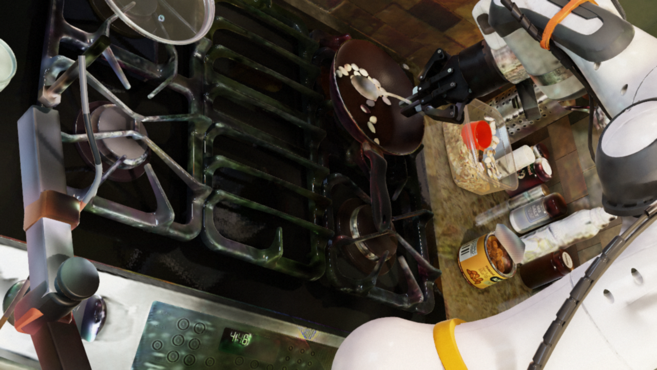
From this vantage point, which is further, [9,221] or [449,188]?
[449,188]

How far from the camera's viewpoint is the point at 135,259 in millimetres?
1067

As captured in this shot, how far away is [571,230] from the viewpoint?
1.610 m

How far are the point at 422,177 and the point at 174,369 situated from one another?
63.8cm

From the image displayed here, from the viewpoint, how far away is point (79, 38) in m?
1.106

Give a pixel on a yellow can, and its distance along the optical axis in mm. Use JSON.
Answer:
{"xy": [473, 260], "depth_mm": 1524}

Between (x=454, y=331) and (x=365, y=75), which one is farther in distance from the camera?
(x=365, y=75)

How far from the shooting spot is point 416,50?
5.542 ft

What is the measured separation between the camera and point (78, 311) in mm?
997

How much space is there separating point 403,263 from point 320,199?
0.570ft

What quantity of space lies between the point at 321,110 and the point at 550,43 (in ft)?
1.404

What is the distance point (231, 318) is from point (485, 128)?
75.0cm

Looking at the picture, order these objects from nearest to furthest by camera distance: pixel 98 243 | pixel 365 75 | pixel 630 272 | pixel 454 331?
pixel 630 272 < pixel 454 331 < pixel 98 243 < pixel 365 75

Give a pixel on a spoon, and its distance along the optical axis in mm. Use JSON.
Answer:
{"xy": [368, 88], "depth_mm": 1367}

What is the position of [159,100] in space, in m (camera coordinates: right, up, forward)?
(-0.224, 0.111, 1.199)

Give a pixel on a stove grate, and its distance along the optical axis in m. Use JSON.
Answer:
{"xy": [417, 304], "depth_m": 1.350}

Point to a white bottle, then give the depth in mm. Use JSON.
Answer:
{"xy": [535, 247], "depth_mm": 1657}

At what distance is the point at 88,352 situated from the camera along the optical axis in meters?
1.020

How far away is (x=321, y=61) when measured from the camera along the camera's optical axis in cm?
149.9

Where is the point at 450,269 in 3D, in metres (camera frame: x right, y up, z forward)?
(0.205, -0.141, 1.525)

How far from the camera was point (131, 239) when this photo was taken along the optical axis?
1075 millimetres
